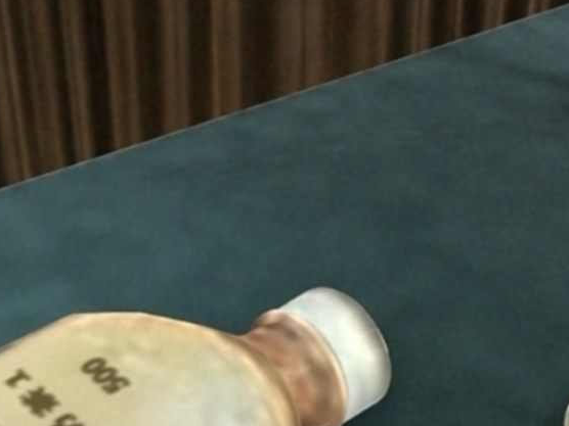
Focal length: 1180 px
depth to the spot at pixel x=179, y=343: 233 mm.
the spot at pixel x=260, y=350 camera range: 248 mm.
the spot at pixel x=200, y=343 camera distance: 235 mm.
the spot at pixel x=117, y=360 depth: 225 mm.
the spot at pixel x=128, y=370 → the spot at pixel x=179, y=343 length: 14 mm.
depth at the spot at pixel x=197, y=423: 212 mm.
